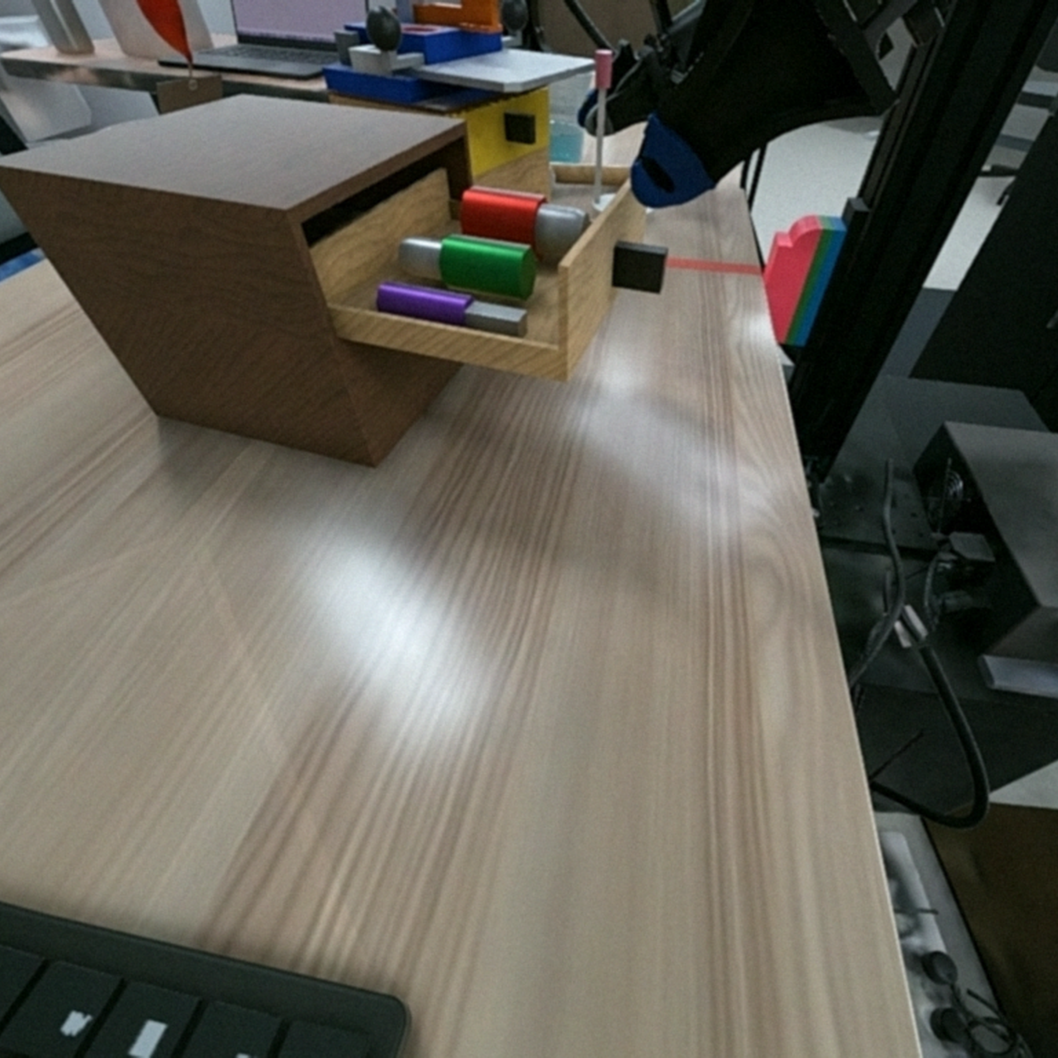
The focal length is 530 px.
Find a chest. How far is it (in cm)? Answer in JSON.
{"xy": [241, 247], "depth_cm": 20.8}
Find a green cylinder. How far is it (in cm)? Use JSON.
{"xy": [511, 261], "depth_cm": 23.8}
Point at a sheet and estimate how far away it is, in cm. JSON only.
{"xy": [531, 68], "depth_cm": 37.5}
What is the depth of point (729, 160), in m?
0.172
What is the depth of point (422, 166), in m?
0.308
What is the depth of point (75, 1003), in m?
0.132
